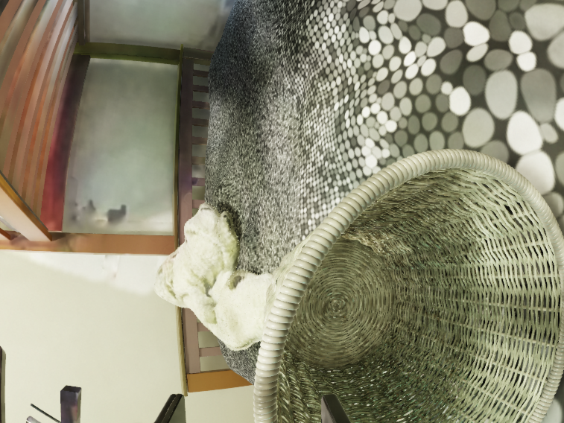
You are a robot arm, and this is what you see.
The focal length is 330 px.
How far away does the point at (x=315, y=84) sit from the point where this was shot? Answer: 62.9 centimeters
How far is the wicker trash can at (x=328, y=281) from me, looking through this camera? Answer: 43.5 centimeters
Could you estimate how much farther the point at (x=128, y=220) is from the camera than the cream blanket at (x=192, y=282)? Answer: 31.7 centimeters
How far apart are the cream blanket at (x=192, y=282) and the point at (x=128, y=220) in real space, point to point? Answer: 52.6 centimeters
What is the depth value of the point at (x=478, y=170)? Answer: 19.8 centimeters
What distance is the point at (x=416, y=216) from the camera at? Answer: 31.7 centimeters
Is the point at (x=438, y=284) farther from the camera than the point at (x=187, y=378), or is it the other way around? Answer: the point at (x=187, y=378)
